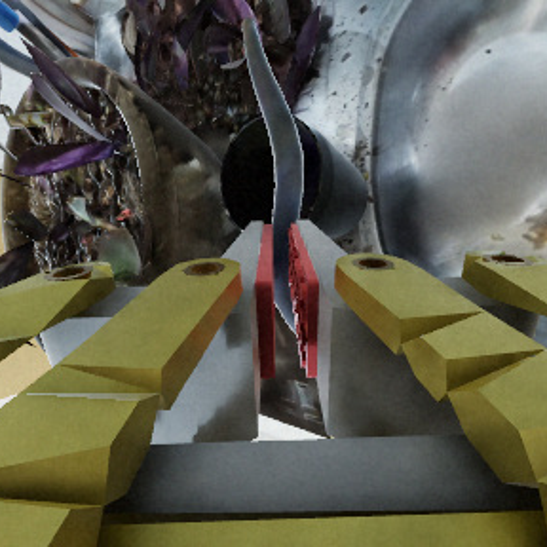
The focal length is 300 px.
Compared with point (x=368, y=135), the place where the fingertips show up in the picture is lower.
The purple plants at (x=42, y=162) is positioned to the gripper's left.
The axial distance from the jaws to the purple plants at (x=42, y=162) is 4.2 inches.
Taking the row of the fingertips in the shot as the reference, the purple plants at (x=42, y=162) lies above it.
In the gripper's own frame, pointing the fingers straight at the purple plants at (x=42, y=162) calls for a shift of 6.0 inches left and 1.2 inches up.
